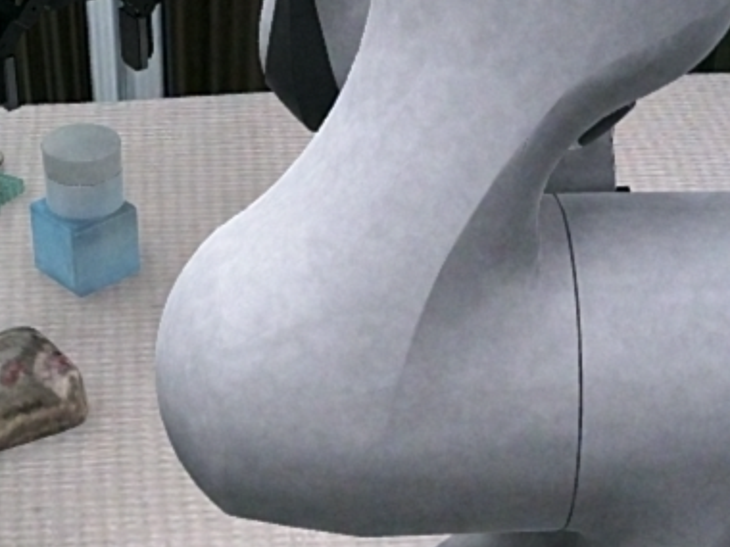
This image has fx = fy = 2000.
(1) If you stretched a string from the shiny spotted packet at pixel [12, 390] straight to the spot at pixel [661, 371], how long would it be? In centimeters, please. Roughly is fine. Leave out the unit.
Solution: 65
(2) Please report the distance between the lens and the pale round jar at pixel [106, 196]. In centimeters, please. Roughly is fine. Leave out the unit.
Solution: 130
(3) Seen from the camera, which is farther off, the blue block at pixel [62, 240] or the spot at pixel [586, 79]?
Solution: blue block at pixel [62, 240]
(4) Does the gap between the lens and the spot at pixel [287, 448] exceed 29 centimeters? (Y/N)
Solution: Y
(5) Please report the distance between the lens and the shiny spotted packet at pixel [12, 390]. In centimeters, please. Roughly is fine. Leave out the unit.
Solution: 118
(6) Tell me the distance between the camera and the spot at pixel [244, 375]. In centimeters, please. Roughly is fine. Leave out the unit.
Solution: 60
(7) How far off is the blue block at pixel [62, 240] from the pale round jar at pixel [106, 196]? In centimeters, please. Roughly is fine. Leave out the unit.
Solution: 4
